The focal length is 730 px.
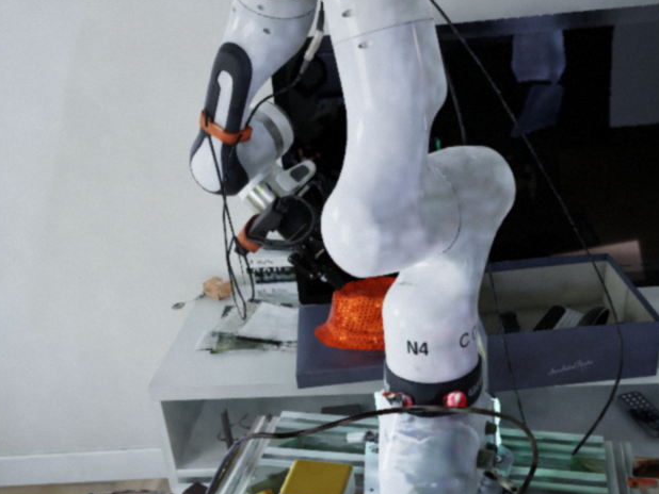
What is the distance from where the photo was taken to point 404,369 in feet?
2.757

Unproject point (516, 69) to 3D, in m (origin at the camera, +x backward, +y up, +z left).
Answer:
(-1.409, 0.343, -0.361)

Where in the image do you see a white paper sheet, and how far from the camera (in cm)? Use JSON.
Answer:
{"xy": [270, 319], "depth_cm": 161.7}

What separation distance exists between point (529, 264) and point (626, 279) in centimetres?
19.0

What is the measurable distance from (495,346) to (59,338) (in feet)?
4.049

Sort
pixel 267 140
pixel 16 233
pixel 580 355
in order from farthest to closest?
1. pixel 16 233
2. pixel 580 355
3. pixel 267 140

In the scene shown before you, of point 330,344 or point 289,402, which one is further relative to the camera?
point 289,402

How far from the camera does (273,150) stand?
1.133 metres

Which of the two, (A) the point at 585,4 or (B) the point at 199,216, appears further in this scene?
(B) the point at 199,216

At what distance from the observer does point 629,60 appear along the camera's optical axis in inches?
54.57

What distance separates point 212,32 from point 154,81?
0.181m

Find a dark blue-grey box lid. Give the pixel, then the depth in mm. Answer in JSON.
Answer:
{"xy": [330, 365], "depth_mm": 1327}

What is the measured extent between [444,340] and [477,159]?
20.5 centimetres

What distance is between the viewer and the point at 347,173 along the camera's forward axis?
0.757m

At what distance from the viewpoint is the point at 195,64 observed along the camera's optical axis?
65.67 inches

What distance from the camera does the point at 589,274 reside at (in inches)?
59.70

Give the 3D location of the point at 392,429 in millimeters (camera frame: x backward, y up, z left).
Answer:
(-842, -211, -73)

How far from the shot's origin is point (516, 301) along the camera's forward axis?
1.542 metres

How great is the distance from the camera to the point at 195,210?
180.6cm
